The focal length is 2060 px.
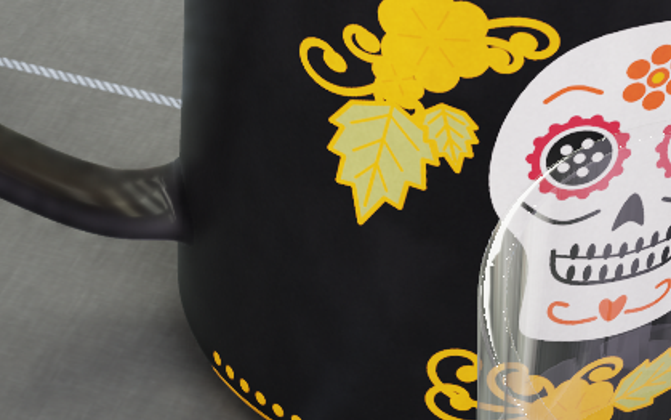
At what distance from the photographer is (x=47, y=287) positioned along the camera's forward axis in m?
0.377

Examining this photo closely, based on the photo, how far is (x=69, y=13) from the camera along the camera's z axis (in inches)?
17.53

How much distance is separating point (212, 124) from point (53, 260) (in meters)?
0.067

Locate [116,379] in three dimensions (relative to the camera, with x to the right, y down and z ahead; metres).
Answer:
(-0.038, 0.029, 0.360)

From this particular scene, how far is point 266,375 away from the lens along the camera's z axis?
0.345 m

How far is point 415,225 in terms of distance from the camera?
0.309 m

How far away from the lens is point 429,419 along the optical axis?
1.092 feet

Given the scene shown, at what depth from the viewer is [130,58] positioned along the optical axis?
434 millimetres

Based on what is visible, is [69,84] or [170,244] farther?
[69,84]

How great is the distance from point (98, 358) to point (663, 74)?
4.81 inches

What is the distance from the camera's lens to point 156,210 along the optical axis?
35.2cm

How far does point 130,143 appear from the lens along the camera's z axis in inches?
16.20

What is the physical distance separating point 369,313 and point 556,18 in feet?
0.209

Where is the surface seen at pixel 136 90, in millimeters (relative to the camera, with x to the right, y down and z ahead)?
(-41, -25, 425)

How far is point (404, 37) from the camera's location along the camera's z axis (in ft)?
0.947

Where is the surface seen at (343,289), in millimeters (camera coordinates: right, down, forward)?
(1, 12, 322)

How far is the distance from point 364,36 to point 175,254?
106mm

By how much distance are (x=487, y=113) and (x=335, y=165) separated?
0.090 ft

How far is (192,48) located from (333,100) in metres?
0.039
